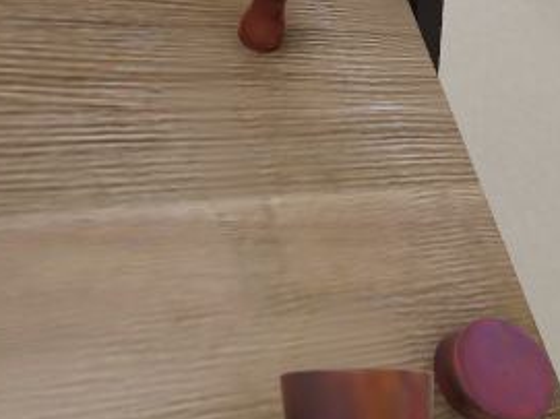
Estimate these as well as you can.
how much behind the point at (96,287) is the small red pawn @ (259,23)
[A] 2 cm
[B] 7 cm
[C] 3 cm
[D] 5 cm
[D] 5 cm
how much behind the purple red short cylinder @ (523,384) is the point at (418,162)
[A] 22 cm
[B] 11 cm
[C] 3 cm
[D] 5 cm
[D] 5 cm
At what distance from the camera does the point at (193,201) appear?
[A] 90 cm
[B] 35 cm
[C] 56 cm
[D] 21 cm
[D] 21 cm
